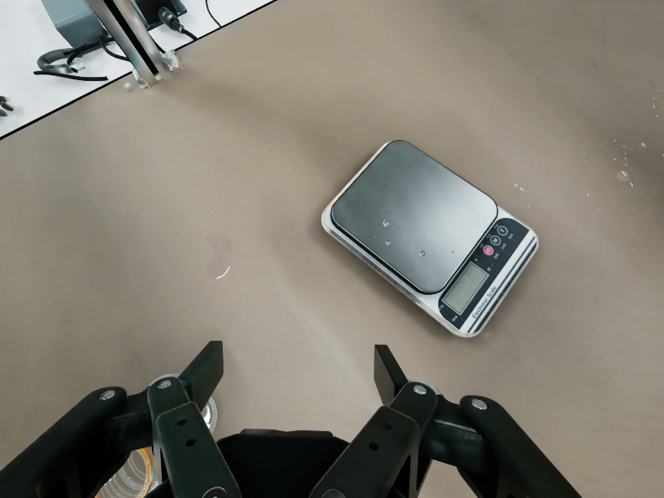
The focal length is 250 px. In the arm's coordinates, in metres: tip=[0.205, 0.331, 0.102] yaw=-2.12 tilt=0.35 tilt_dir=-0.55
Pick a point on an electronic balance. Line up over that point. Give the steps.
Electronic balance: pixel (428, 240)
Going straight down, the gripper lands at: (305, 331)
Offset right in the picture: about 0.129 m
Offset up in the picture: about 0.096 m
Picture right, in the arm's axes = (cos(yaw), sin(yaw)) = (cos(-2.12), sin(-2.12)) = (-0.522, -0.853)
Picture up, in the arm's axes = (-sin(yaw), cos(yaw)) = (0.853, -0.522)
Move = offset right * picture right + offset up * picture up = 0.129 * (-0.522, -0.853) + 0.096 * (0.853, -0.522) = (0.015, -0.160) m
Goal = tip + move = (0.205, 0.331) + (0.015, -0.160) = (0.220, 0.171) m
Length of the move = sqrt(0.015^2 + (-0.160)^2) = 0.161 m
Lined up to begin with (within 0.02 m)? 0.161 >= 0.02, so no
